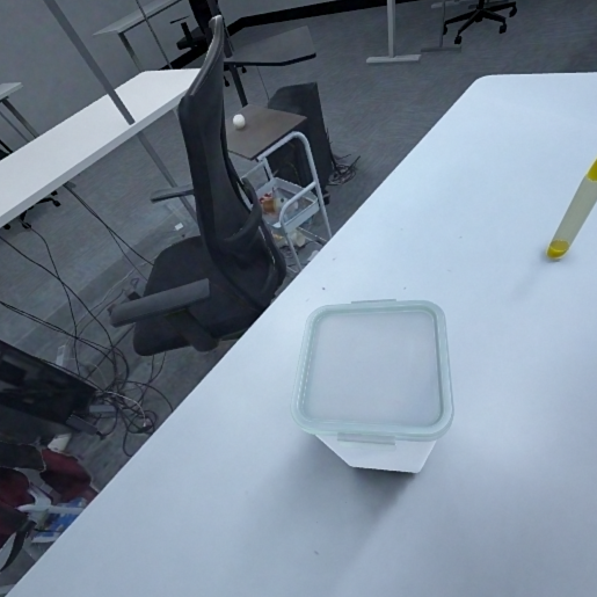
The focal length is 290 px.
Looking through the camera, the translucent glue tube at pixel (581, 209) is about 34.7 centimeters away.
Looking through the camera, the spot at (481, 142) is about 63.7 centimeters away.
Looking through the camera, the spot at (395, 596) is about 20.7 centimeters away.
Looking through the camera, the spot at (349, 371) is about 18.8 centimeters away.
Looking through the camera, the spot at (136, 557) is about 30.0 centimeters away.
Looking through the camera, the spot at (60, 573) is about 31.4 centimeters away.
From the viewpoint of this photo, the spot at (438, 335) is 18.2 centimeters away.
Along the camera's viewing axis, the spot at (553, 401) is 27.8 centimeters out.
